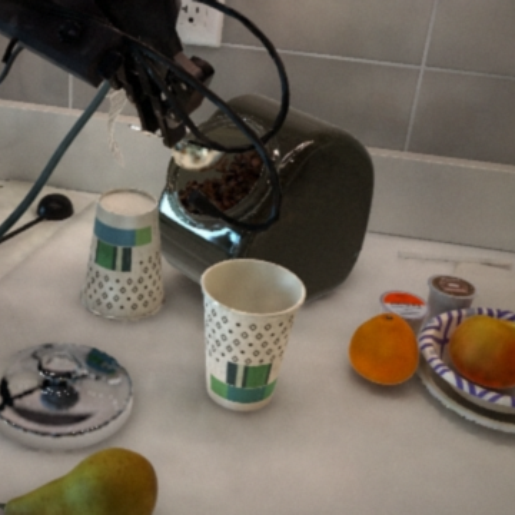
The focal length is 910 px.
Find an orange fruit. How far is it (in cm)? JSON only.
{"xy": [386, 358], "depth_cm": 81.8}
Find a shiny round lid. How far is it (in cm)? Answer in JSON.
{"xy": [33, 412], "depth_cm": 76.8}
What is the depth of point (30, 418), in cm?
76.3
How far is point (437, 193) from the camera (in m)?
1.055
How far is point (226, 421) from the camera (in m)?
0.796
